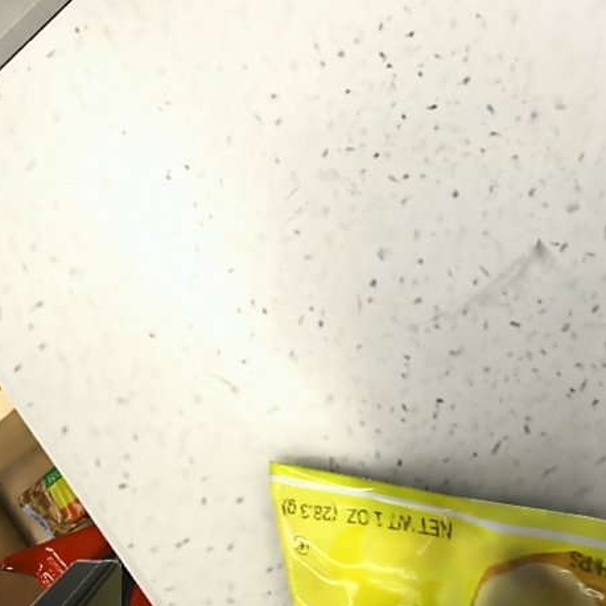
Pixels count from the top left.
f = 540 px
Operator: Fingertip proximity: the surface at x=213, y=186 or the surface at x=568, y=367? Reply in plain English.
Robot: The surface at x=568, y=367 is nearest.
